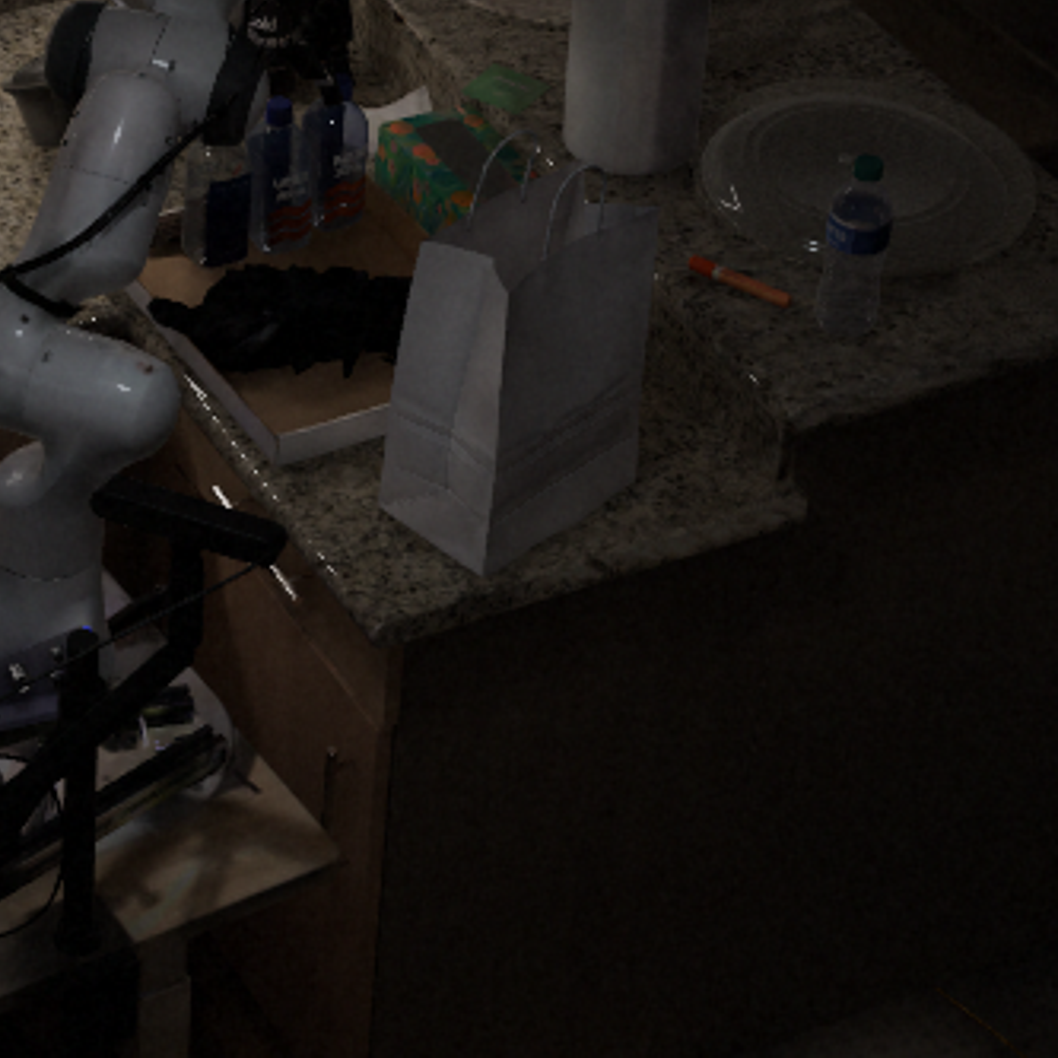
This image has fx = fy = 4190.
> What's the physical length of the white carrier bag seen at (x=481, y=440)?
That's around 0.4 meters.
> For this image, determine the depth of the white carrier bag seen at (x=481, y=440).
About 4.1 meters from the camera.
